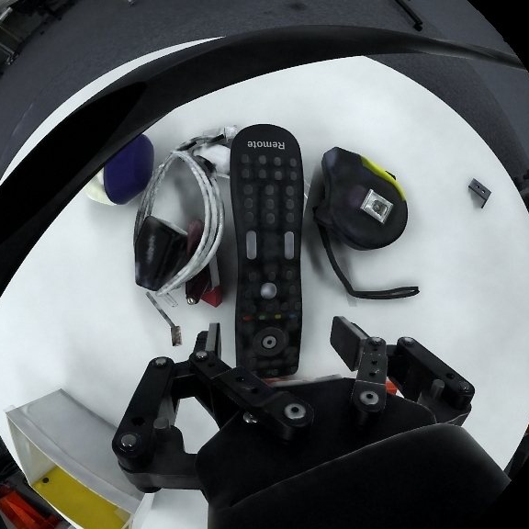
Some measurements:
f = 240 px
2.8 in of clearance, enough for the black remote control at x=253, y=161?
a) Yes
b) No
a
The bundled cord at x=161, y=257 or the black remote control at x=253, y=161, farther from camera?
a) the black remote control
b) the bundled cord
b
